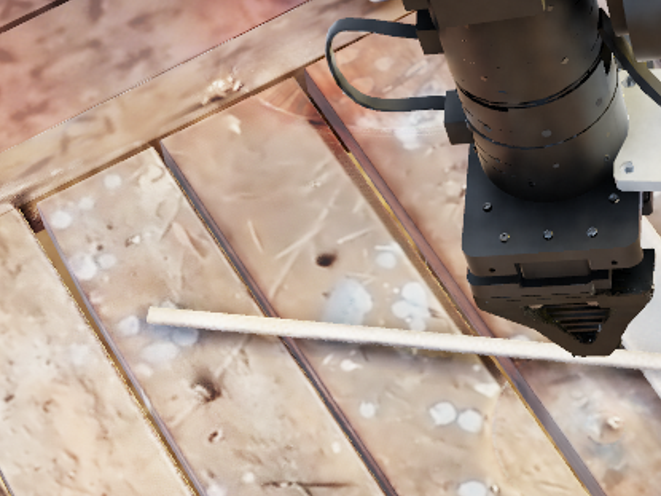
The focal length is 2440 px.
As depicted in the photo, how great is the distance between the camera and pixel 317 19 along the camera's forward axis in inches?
47.35

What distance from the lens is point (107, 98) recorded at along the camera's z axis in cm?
119.3

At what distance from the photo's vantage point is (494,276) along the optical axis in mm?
909

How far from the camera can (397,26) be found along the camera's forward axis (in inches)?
34.18

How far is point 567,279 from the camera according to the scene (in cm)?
90.3

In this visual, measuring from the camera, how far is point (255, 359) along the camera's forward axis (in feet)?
3.593

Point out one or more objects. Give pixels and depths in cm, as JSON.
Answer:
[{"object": "long thin cream rod", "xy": [521, 350], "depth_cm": 107.4}]

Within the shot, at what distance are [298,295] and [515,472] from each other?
0.441ft

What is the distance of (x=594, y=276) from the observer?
2.955 ft

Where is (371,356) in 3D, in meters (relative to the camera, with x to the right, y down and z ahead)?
(0.018, 0.048, 1.089)

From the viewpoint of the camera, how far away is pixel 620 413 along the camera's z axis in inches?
41.70

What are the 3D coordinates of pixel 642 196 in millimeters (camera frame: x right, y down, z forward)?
(115, -19, 911)
